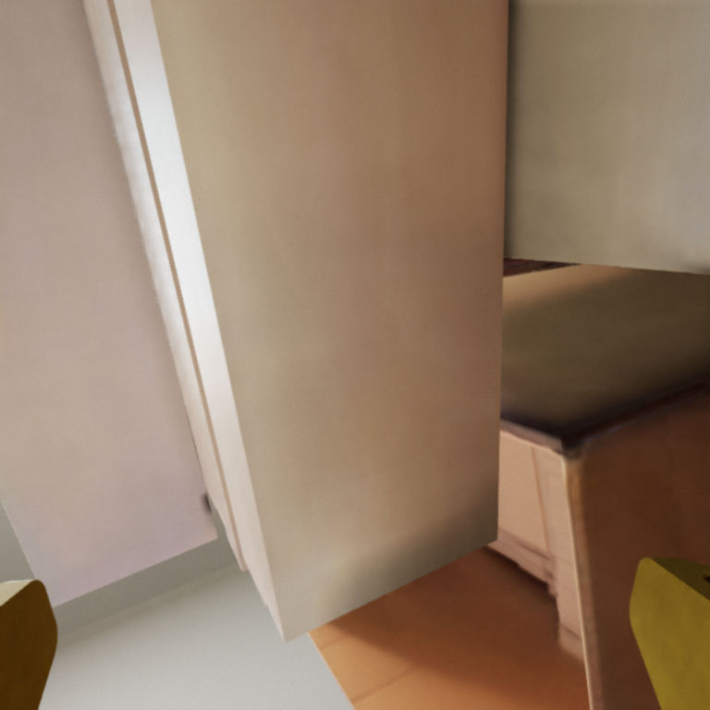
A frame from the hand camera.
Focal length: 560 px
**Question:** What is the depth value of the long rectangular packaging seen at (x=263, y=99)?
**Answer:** 0.07 m

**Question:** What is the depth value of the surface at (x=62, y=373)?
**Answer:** 0.16 m

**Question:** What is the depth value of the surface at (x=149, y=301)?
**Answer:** 0.16 m

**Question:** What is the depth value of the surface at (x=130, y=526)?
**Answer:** 0.18 m

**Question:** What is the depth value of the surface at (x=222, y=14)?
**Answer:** 0.06 m

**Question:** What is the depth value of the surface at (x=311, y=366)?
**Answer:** 0.09 m

